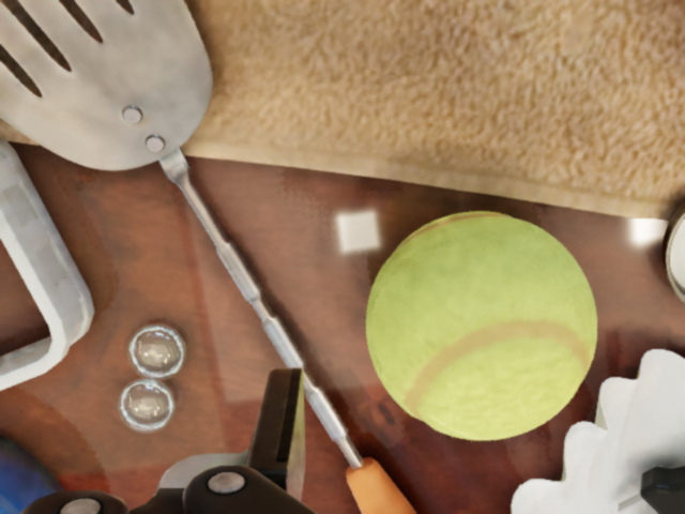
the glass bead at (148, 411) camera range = 26.9 centimetres
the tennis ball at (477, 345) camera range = 20.2 centimetres
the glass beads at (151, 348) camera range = 26.3 centimetres
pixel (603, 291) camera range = 26.3 centimetres
